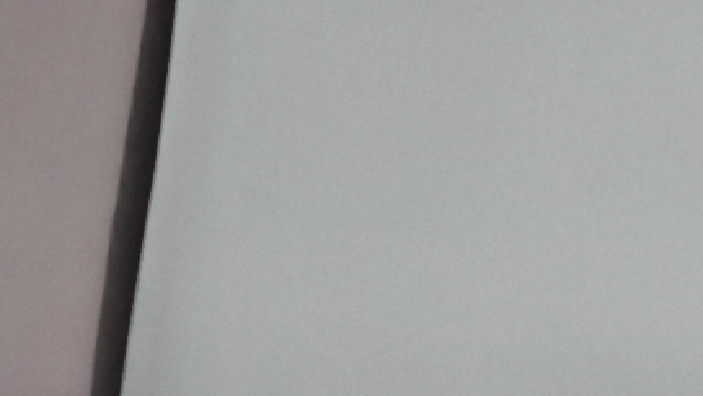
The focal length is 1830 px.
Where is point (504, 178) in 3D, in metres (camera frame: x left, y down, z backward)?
(-0.013, -0.002, -0.159)

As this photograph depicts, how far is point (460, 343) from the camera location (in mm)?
158

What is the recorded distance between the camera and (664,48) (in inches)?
6.41

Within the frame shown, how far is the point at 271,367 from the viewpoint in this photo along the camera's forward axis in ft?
0.52

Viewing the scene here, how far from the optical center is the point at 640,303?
159 millimetres

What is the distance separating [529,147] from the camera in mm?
160

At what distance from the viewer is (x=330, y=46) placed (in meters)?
0.16

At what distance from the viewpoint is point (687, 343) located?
15.9cm

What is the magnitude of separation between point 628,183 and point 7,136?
5.9cm

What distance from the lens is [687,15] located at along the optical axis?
0.16 meters

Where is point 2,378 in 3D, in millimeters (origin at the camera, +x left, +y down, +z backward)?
(32, 17, -174)

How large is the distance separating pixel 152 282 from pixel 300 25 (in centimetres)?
2.6

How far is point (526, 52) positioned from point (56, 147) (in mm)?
46

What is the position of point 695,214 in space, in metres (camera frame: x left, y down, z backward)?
(-0.030, 0.001, -0.160)

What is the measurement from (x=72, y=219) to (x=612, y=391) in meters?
0.05

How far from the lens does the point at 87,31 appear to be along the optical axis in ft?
0.58
